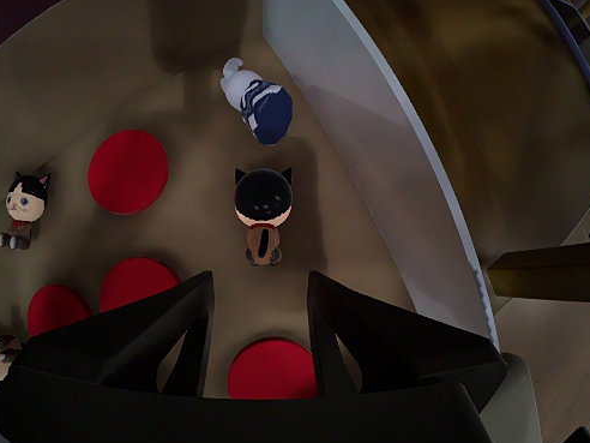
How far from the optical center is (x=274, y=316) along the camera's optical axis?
0.472 ft

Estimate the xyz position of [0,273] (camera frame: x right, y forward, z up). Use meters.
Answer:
(-0.178, 0.129, -0.029)

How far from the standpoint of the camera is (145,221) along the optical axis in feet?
0.47

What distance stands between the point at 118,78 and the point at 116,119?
2.7 cm

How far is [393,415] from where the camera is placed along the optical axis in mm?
32

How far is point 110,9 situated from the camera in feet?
0.30

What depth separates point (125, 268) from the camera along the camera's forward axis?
13.2cm

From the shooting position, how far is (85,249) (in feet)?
0.45

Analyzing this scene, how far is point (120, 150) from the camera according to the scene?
140 mm

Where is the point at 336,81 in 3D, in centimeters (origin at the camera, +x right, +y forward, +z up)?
(1.9, 12.5, 6.0)

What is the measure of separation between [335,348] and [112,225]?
12.3 centimetres

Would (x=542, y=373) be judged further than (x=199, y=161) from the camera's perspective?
Yes

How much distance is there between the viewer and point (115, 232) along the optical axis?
0.14m

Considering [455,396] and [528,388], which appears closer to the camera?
[455,396]

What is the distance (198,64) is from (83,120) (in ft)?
0.24

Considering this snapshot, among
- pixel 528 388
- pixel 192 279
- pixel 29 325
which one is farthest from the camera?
pixel 528 388

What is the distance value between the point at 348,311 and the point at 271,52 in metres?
0.16
